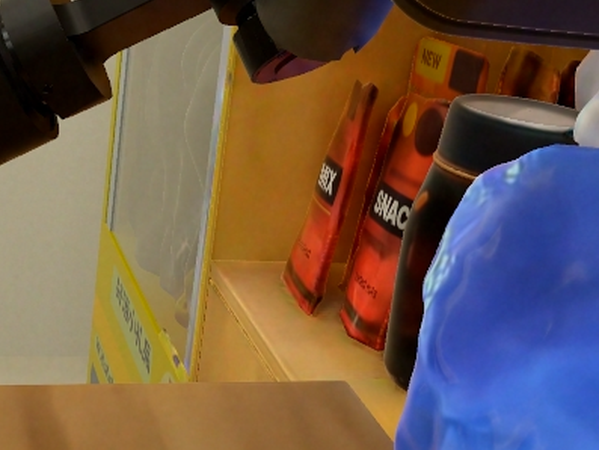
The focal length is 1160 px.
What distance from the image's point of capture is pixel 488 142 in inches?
28.90

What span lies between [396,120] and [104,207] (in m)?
0.68

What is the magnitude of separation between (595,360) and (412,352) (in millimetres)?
308

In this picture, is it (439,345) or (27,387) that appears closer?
(439,345)

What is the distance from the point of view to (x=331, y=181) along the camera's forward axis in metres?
0.93

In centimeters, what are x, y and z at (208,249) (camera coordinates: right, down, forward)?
(-8.0, 2.2, 102.3)

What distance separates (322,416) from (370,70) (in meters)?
0.43

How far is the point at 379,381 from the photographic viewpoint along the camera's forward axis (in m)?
0.81

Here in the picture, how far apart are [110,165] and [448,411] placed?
1.15m

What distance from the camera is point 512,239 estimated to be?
0.53m

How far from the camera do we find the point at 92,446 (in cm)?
58.0

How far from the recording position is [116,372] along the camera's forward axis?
1450 mm

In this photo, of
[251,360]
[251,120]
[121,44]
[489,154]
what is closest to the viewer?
[121,44]

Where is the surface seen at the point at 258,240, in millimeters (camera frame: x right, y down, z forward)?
(-36, 14, 1023)

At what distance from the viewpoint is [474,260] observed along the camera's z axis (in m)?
0.52

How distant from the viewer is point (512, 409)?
1.473 ft

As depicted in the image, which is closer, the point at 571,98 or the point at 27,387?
the point at 27,387

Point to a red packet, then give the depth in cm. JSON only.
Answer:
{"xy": [319, 248], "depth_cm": 91.5}
